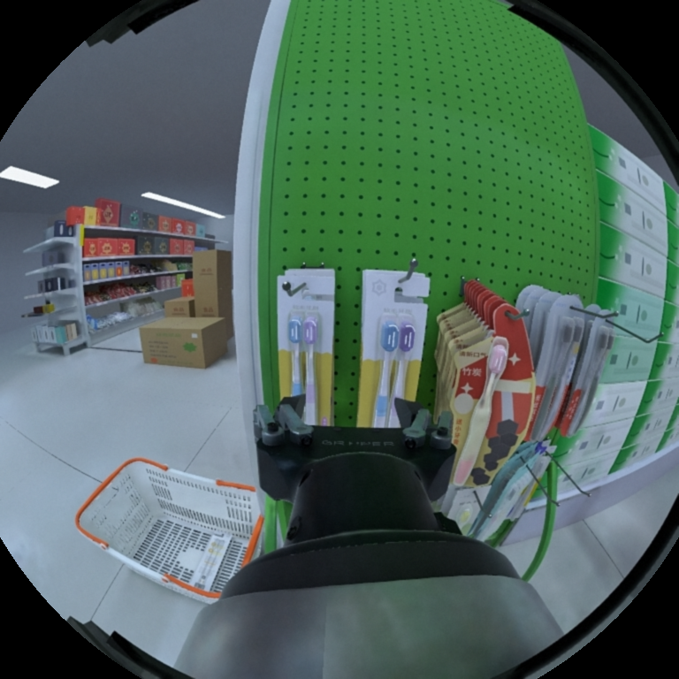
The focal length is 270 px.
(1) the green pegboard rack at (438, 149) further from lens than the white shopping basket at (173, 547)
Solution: No
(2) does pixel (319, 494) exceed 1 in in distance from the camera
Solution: Yes
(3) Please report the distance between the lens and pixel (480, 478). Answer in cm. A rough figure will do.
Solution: Approx. 28 cm
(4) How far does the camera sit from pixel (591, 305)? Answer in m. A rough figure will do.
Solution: Approx. 0.29 m
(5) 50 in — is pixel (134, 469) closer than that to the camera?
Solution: Yes
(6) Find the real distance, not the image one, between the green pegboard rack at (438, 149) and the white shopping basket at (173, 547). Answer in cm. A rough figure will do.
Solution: Approx. 116 cm
